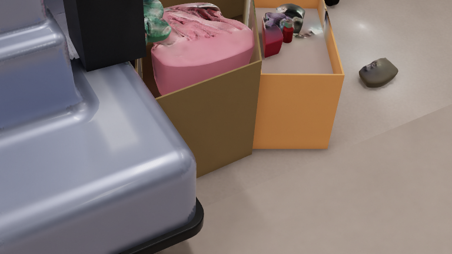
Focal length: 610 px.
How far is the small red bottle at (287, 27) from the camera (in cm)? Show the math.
Real span ≈ 6.6 cm
Opposite edges: (286, 42), (289, 19)
Span in the image = √((289 - 286)² + (42 - 19)²) = 23 px
Distance = focal length × real span / span in the image = 610 × 6.6 / 23 = 175.0 cm
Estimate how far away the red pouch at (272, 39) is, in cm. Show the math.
Real span ≈ 9.0 cm
Opposite edges: (271, 22), (274, 55)
Span in the image = √((274 - 271)² + (55 - 22)²) = 33 px
Distance = focal length × real span / span in the image = 610 × 9.0 / 33 = 166.4 cm
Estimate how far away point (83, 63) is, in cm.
135.9
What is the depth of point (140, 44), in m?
1.364
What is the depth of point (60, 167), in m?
1.151
